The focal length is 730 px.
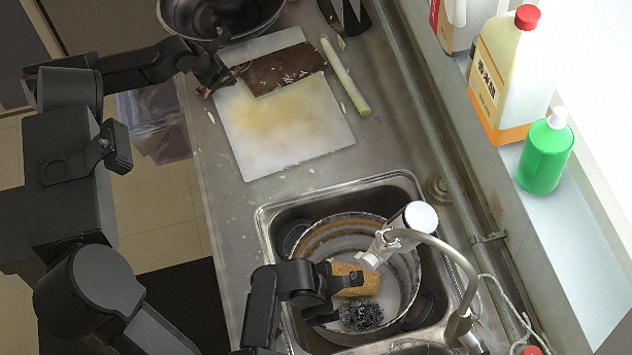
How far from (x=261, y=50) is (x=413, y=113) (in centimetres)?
43.4

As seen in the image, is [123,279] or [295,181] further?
[295,181]

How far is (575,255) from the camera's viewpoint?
1.272 meters

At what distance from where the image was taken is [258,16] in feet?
6.359

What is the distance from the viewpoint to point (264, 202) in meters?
1.638

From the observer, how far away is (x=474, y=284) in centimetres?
120.6

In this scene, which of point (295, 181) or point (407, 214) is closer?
point (407, 214)

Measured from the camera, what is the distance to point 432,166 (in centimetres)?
166.0

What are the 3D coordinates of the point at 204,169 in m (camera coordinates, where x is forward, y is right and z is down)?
(1.696, -0.259, -0.019)

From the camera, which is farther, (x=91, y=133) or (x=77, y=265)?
(x=91, y=133)

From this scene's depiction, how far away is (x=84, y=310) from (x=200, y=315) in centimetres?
104.7

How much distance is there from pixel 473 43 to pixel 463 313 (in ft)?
1.693

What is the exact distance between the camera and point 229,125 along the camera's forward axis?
1754 mm

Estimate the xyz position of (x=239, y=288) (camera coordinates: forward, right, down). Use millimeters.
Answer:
(1530, -161, 235)

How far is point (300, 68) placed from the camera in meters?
1.829

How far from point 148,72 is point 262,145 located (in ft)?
1.002

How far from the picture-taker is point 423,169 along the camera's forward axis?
1.657m
